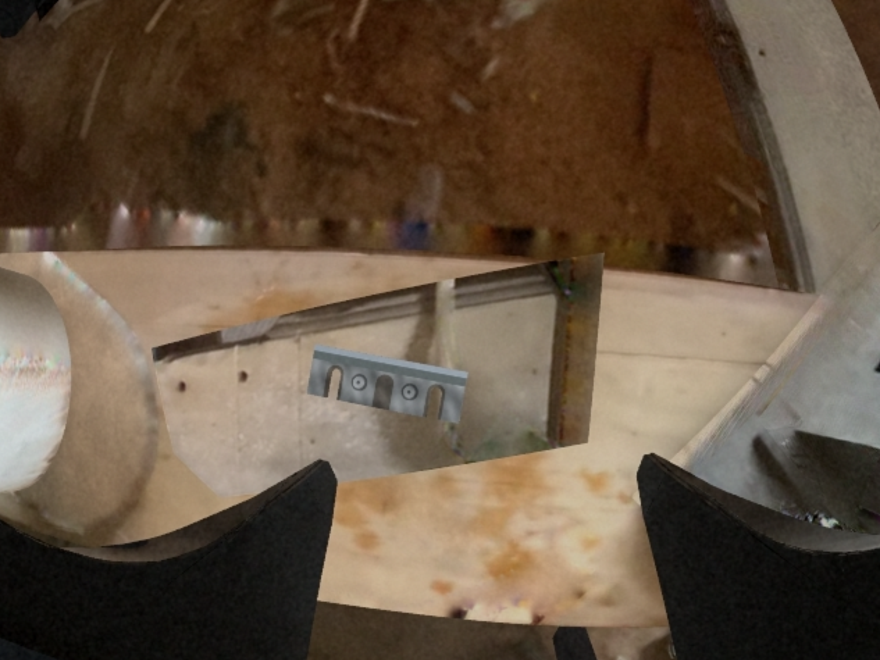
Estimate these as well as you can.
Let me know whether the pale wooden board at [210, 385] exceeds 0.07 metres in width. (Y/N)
Y.
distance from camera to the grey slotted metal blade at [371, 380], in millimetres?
About 285 millimetres.
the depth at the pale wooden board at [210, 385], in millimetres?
I'd estimate 289 millimetres.
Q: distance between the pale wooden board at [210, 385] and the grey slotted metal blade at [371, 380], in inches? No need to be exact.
About 4 inches apart.
